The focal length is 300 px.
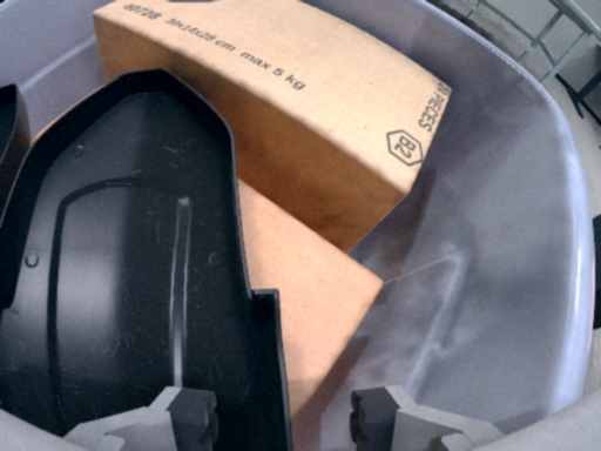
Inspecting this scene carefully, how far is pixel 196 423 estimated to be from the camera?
6.1 cm

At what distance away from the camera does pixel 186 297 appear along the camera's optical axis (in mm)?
126

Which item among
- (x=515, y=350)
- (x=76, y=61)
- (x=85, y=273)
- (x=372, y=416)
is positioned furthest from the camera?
(x=76, y=61)

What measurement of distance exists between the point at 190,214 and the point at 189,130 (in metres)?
0.06

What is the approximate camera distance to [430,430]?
5.3 cm

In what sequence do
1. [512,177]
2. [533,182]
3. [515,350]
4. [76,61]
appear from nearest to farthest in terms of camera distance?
[515,350], [533,182], [512,177], [76,61]

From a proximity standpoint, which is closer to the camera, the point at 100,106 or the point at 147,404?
the point at 147,404

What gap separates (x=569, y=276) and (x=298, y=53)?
19.9 cm

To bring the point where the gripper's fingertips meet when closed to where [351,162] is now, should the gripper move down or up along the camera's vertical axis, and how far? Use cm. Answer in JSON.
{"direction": "up", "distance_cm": 9.0}

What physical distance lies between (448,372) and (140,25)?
0.29m

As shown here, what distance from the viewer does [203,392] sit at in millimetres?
73

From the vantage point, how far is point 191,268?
132 millimetres

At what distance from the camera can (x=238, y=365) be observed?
0.368 ft

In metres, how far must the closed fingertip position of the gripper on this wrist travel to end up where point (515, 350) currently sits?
0.10

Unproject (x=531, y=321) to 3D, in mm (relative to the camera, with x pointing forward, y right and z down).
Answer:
(97, 100, 41)

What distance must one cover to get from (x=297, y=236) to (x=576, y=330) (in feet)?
0.47

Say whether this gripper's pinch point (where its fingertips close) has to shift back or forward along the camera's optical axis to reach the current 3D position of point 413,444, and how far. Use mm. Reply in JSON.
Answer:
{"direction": "back", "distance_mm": 24}

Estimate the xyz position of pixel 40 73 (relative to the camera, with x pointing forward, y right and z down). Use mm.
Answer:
(181, -250, -146)

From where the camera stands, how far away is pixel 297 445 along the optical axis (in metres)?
0.18

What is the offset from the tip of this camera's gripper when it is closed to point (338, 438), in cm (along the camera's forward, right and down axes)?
(7.3, 2.9, 7.6)

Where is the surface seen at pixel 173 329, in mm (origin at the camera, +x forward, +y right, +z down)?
(118, -56, 46)

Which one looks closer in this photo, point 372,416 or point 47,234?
point 372,416

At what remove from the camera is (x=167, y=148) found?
16.2 centimetres

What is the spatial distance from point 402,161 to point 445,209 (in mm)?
152

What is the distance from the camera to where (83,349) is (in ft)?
0.34

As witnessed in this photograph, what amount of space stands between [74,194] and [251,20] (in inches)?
6.75

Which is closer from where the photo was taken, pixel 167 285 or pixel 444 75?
pixel 167 285
